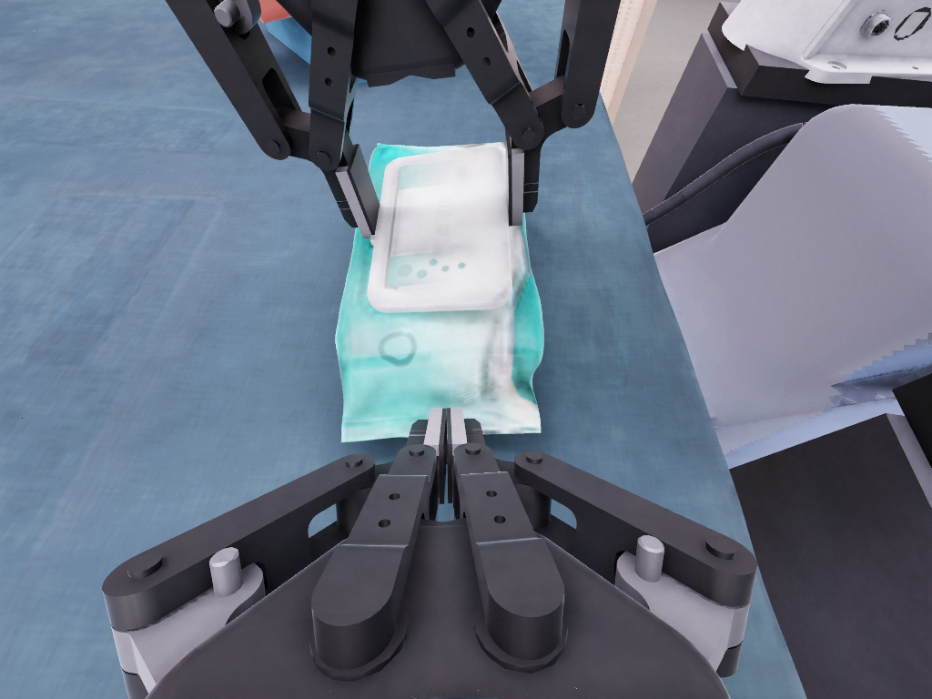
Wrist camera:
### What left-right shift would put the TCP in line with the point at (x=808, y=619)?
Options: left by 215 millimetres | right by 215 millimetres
right by 215 millimetres

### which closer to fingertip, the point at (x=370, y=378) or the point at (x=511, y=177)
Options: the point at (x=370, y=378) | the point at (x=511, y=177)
the point at (x=370, y=378)

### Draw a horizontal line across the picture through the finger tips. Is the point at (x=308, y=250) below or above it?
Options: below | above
above

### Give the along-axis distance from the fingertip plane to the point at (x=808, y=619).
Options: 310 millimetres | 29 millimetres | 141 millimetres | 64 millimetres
29 millimetres

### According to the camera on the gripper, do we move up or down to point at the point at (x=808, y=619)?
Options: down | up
down

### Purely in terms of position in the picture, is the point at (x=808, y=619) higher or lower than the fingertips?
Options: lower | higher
lower

